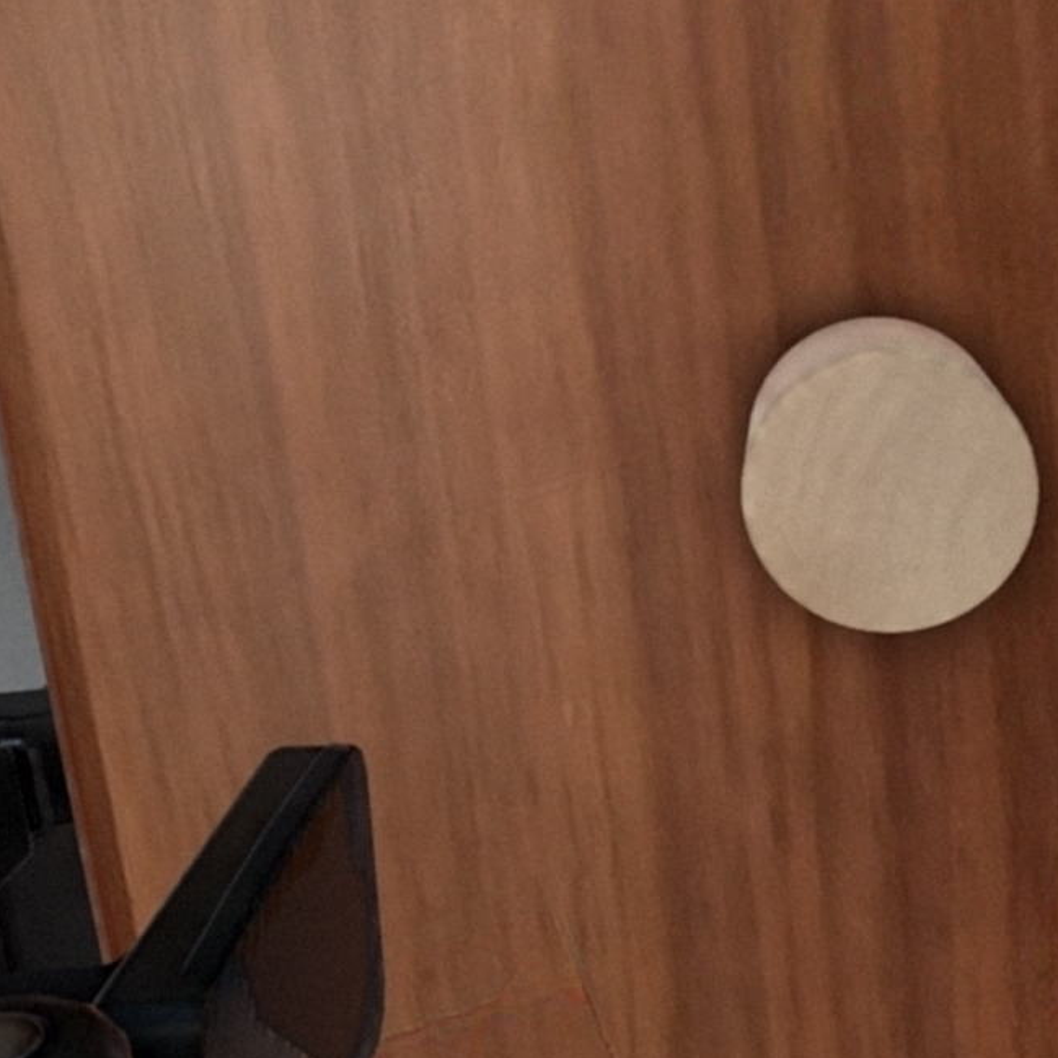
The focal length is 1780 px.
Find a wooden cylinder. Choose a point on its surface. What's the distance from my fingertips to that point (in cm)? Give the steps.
Where the fingertips would meet: at (777, 851), depth ≈ 12.9 cm
Wooden cylinder: at (892, 501), depth ≈ 17.5 cm
Ahead = object depth - fingertip depth = 17.5 - 12.9 = 4.6 cm
Right of the fingertips ≈ 1.1 cm
Down from the fingertips ≈ -2.4 cm
Total distance = √(ahead² + right² + down²) = √(4.6² + 1.1² + (-2.4)²) = 5.3 cm
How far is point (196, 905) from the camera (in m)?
0.097
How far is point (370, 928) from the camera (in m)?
0.123
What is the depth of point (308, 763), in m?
0.116
